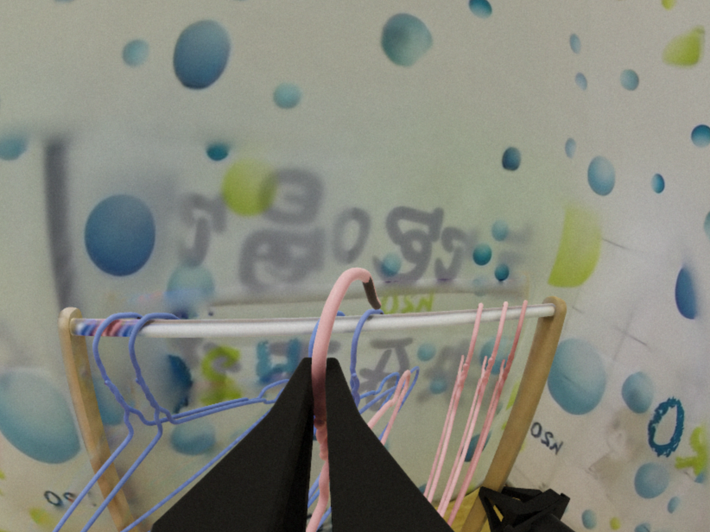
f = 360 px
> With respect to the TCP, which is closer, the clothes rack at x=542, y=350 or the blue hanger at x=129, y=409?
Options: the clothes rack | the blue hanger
the blue hanger
